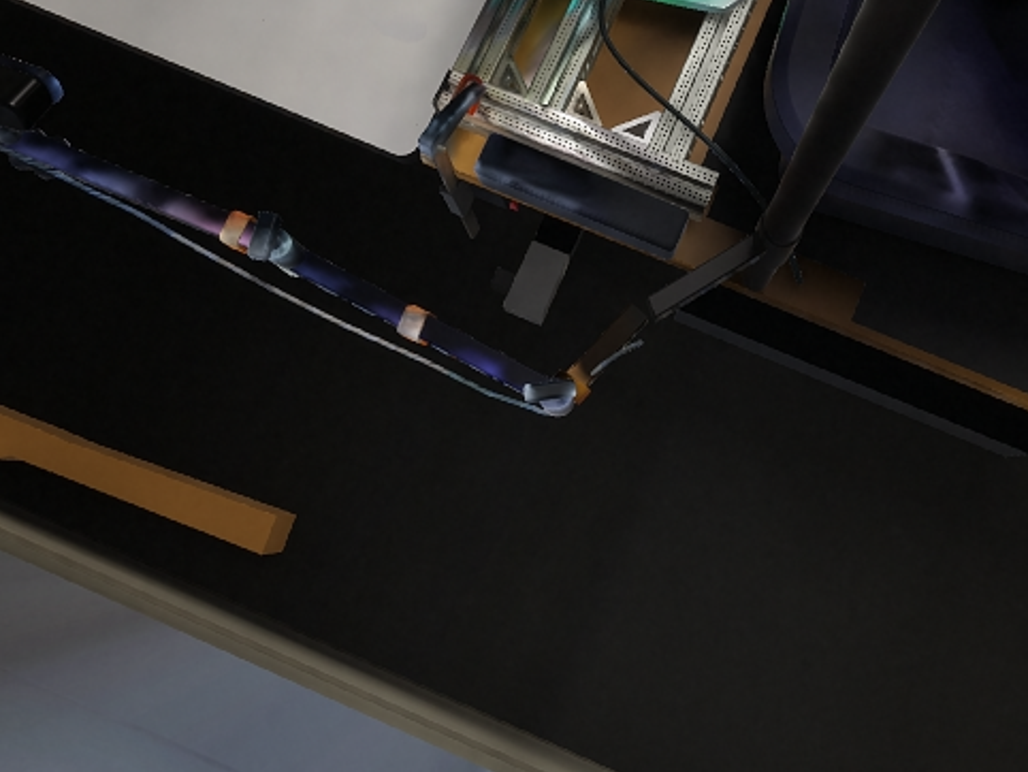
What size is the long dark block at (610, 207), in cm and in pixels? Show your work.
Physical span ≈ 20.0 cm
Edge pixels: (480, 155), (682, 236)
Span in pixels = sqrt((682 - 480)^2 + (236 - 155)^2) = 218 px
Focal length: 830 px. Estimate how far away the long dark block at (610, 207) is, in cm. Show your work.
Depth = focal length * physical span / span in pixels = 830 * 20.0 / 218 = 76.1 cm
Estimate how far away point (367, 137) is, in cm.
80.8
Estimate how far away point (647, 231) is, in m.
0.750
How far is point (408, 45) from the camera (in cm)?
82.7
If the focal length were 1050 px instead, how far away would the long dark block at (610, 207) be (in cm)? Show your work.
Depth = focal length * physical span / span in pixels = 1050 * 20.0 / 218 = 96.3 cm
